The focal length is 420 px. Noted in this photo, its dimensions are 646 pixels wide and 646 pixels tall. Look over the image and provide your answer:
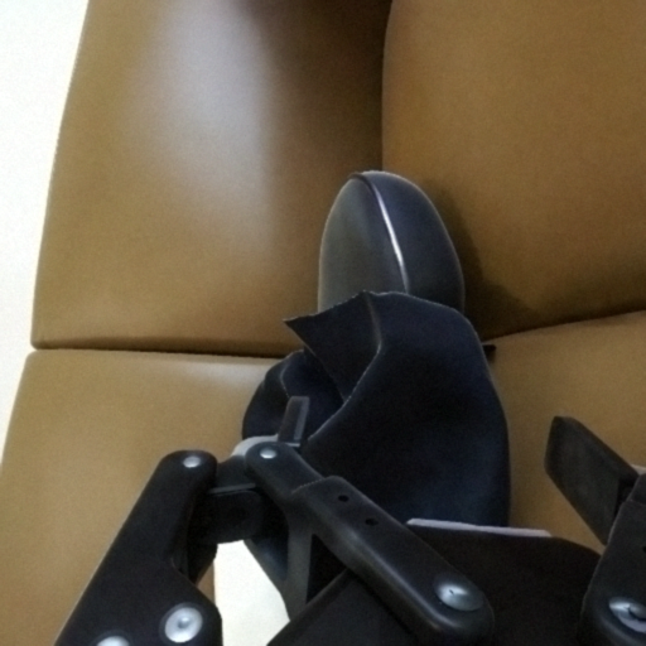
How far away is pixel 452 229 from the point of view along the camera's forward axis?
13.19 inches

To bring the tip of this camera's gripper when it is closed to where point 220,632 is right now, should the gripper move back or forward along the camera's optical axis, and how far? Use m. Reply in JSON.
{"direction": "back", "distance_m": 0.102}

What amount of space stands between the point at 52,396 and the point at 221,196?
302mm

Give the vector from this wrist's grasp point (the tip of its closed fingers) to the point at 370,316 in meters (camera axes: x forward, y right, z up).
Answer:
(0.059, -0.012, 0.039)

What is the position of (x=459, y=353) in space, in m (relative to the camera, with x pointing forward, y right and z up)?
(0.203, 0.066, -0.015)

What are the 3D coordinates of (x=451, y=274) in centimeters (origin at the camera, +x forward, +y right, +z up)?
(27.7, 8.4, 3.2)

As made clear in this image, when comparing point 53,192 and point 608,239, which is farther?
point 53,192

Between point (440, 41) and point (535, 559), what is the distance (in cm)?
40.4

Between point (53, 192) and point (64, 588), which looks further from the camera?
point (53, 192)

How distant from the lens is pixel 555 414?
0.218 meters

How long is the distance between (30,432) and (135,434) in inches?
5.04

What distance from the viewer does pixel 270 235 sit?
50.1 cm

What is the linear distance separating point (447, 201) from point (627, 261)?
16.4 centimetres

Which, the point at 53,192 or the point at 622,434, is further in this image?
the point at 53,192

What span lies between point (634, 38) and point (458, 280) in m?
0.145

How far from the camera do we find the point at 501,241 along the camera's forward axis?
10.83 inches

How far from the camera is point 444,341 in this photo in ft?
0.669

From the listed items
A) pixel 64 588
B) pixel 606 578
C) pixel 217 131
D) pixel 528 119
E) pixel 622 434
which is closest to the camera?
pixel 606 578

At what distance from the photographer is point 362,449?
22.1cm

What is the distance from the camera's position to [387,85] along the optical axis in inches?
21.43

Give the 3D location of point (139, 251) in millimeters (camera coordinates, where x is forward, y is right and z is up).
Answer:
(496, -216, 84)

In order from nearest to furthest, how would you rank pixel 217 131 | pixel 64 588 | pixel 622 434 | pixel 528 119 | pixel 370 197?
pixel 622 434 < pixel 528 119 < pixel 370 197 < pixel 64 588 < pixel 217 131

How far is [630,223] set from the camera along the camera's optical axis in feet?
0.626

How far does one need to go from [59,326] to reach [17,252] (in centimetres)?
22.1

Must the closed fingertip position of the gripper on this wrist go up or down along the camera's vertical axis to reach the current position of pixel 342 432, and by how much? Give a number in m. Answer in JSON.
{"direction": "down", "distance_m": 0.020}

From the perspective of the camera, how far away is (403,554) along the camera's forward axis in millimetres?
70

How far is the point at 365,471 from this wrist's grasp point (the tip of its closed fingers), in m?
0.086
